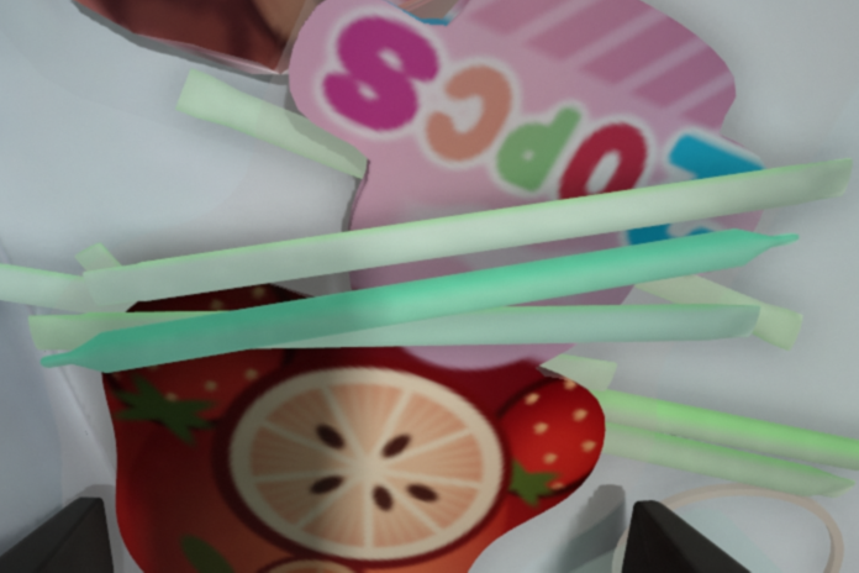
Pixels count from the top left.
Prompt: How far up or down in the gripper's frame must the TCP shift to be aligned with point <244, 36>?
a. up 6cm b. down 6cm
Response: a

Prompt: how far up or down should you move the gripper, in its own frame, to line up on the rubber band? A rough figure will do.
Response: Down 1cm

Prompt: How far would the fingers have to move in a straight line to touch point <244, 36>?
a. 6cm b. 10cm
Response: a

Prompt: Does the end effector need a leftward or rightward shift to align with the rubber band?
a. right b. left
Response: a

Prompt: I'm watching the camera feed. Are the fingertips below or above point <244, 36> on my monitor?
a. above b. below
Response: b

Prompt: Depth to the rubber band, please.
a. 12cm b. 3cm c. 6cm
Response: a

